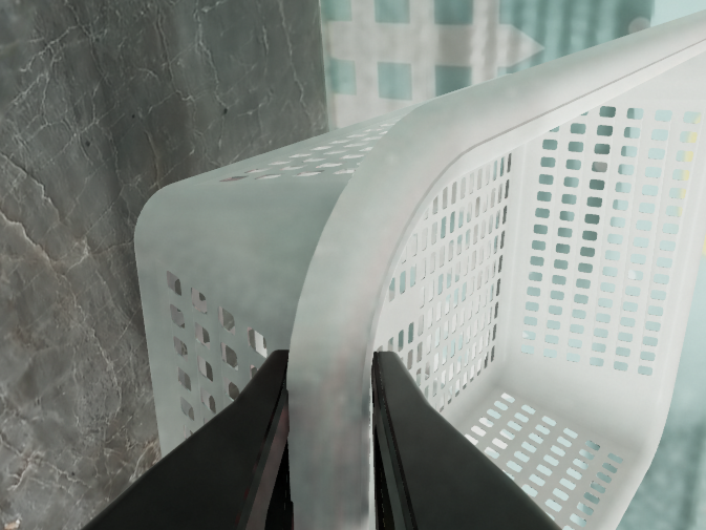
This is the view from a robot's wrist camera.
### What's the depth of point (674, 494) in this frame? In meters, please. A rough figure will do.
0.62 m.

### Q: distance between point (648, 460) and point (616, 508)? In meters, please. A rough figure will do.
0.06 m.

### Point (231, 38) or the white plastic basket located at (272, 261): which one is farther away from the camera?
Point (231, 38).

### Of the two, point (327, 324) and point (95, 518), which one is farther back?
Point (327, 324).

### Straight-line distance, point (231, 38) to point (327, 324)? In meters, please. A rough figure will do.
0.38 m.

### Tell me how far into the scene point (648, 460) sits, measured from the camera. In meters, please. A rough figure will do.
0.44 m.

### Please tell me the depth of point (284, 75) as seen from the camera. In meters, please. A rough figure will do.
0.52 m.

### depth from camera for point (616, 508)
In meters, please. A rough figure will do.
0.40 m.

